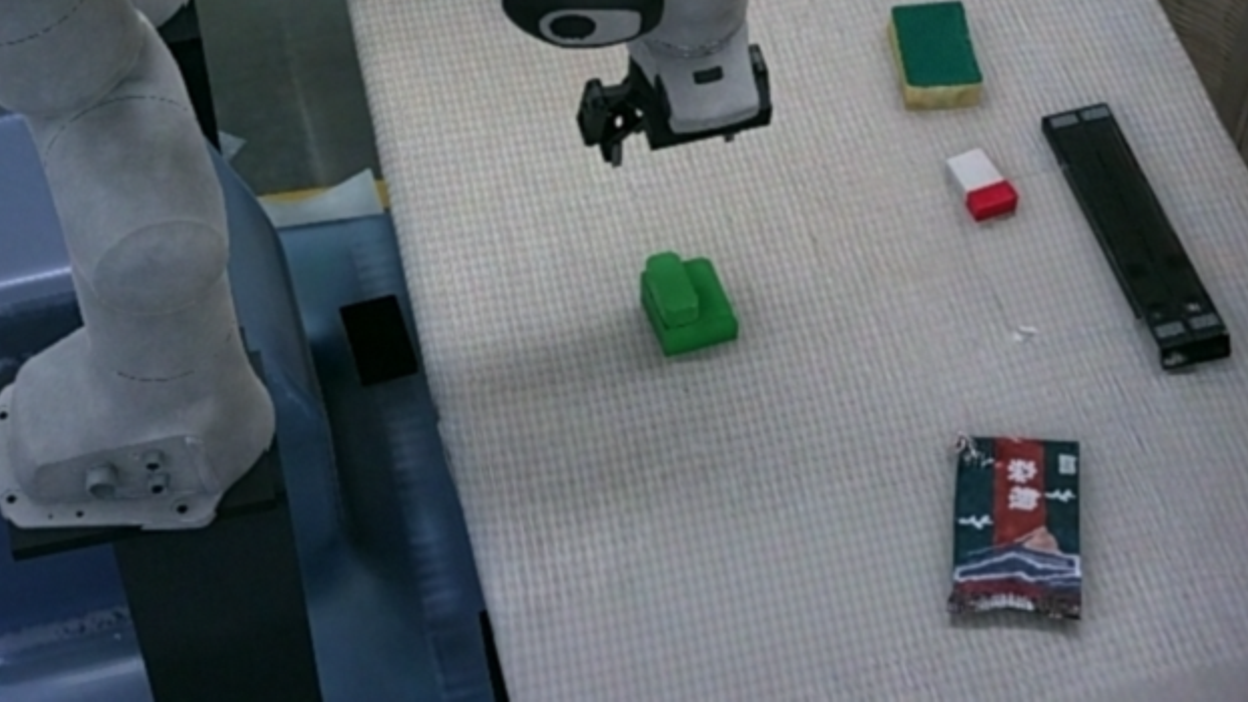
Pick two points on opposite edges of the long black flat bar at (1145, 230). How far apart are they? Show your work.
Actual span ≈ 6.3 cm
Edge pixels: (1103, 253), (1169, 219)
Apparent span = √((1169 - 1103)² + (253 - 219)²) = 74 px
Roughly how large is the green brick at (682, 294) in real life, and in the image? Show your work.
Actual span ≈ 8.3 cm
Edge pixels: (666, 252), (704, 347)
Apparent span = √((704 - 666)² + (347 - 252)²) = 102 px
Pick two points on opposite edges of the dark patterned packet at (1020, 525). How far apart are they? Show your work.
Actual span ≈ 9.5 cm
Edge pixels: (953, 525), (1079, 525)
Apparent span = 1079 - 953 = 126 px
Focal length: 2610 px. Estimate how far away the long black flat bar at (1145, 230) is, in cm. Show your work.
Depth = focal length · actual span / apparent span = 2610 · 6.3 / 74 = 222.2 cm
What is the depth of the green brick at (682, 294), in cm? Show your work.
Depth = focal length · actual span / apparent span = 2610 · 8.3 / 102 = 212.4 cm
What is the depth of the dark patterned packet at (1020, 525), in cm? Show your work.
Depth = focal length · actual span / apparent span = 2610 · 9.5 / 126 = 196.8 cm
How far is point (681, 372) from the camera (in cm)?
210.3
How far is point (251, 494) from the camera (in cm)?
201.4
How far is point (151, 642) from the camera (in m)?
2.150
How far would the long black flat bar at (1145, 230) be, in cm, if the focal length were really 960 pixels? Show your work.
Depth = focal length · actual span / apparent span = 960 · 6.3 / 74 = 81.7 cm
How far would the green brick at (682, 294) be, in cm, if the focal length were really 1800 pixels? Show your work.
Depth = focal length · actual span / apparent span = 1800 · 8.3 / 102 = 146.5 cm
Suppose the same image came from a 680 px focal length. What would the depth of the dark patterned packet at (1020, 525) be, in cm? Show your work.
Depth = focal length · actual span / apparent span = 680 · 9.5 / 126 = 51.3 cm
